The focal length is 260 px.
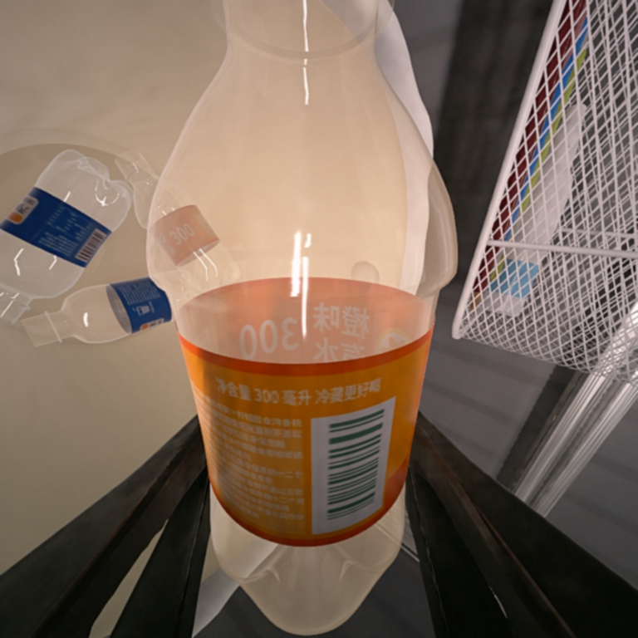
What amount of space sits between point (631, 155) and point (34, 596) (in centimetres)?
20.3

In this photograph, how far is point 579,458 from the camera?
0.734 feet

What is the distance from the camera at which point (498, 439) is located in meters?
0.29

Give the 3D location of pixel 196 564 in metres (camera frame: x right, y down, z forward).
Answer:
(-0.036, 0.072, 0.076)

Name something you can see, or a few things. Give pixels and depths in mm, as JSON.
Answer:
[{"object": "clear plastic bottle", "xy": [264, 198], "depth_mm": 30}, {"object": "white mesh basket", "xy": [547, 35], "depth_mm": 102}]

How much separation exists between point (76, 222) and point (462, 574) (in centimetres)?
32.0

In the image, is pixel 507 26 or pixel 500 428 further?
pixel 500 428

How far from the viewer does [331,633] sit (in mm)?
315

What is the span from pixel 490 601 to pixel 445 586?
0.038ft

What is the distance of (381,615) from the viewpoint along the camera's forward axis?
330mm

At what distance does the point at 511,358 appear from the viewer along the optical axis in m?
0.26

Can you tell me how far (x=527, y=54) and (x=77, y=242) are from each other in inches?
15.27

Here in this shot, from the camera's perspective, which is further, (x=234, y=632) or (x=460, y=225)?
(x=234, y=632)

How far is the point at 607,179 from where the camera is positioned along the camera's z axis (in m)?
0.19

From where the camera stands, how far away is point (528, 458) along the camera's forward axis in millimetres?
267

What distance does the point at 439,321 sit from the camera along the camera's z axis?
0.975 ft

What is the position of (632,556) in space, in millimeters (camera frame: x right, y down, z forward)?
(299, 227, 247)
